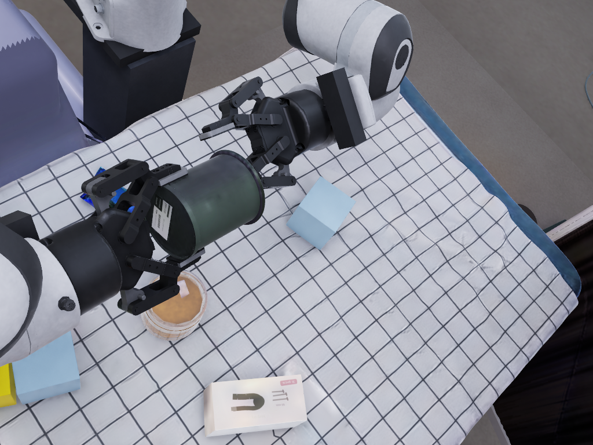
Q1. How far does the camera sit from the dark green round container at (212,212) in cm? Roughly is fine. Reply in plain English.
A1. Approximately 59 cm.

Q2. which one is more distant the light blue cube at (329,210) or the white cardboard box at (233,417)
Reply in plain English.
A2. The light blue cube is farther.

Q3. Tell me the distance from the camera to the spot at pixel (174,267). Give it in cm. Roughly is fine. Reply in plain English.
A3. I'd say 60 cm.

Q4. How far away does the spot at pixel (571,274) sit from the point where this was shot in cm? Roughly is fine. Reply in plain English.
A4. It's about 111 cm away.

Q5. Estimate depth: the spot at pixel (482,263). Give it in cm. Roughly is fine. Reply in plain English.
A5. 106 cm, roughly.

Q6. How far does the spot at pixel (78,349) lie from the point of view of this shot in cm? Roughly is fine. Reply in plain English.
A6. Estimated at 79 cm.

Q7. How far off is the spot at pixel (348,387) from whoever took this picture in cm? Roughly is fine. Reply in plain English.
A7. That's 88 cm.

